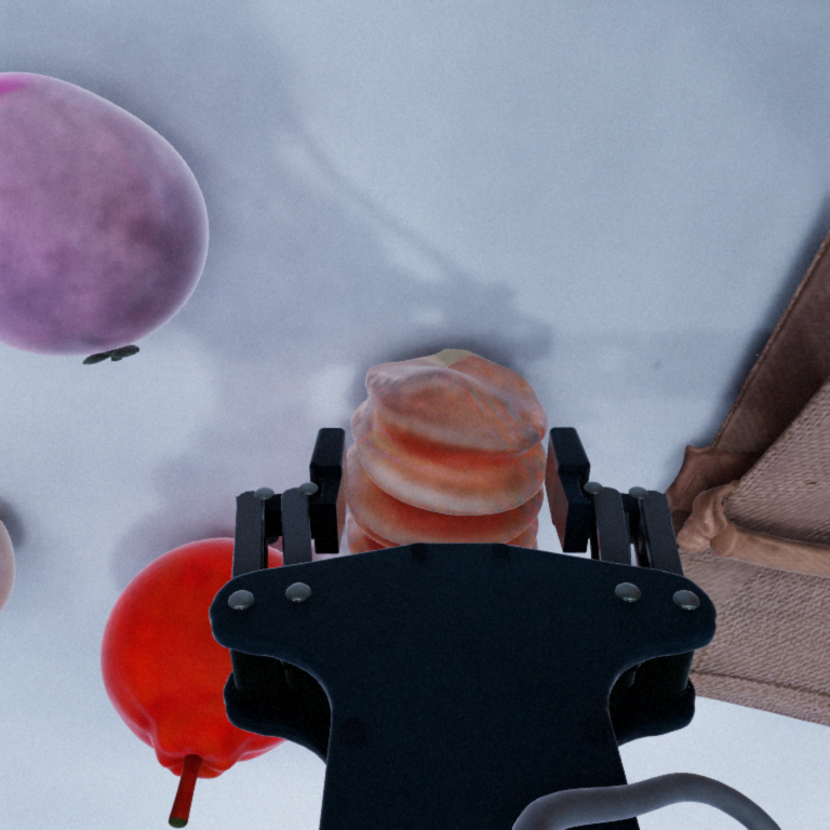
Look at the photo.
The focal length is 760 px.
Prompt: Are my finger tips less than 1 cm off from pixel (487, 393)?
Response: No

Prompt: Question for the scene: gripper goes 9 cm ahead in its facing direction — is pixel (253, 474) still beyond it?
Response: No

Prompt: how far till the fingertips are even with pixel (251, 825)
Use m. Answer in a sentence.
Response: Only counting the approach direction, pixel (251, 825) is forward of the fingertip plane by 0.099 m.

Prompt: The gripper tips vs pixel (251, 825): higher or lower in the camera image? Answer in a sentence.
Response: The gripper tips are higher in the camera image.

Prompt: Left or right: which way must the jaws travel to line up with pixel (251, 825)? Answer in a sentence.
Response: To reach pixel (251, 825), the hand has to go left.

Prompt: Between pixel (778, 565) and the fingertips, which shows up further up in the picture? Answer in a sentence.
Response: In the picture, the fingertips appear further up.

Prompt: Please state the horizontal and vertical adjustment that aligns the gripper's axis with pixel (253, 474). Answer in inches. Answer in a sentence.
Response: The alignment correction needed for pixel (253, 474) in the gripper frame is 2.6 in left and 1.8 in down.

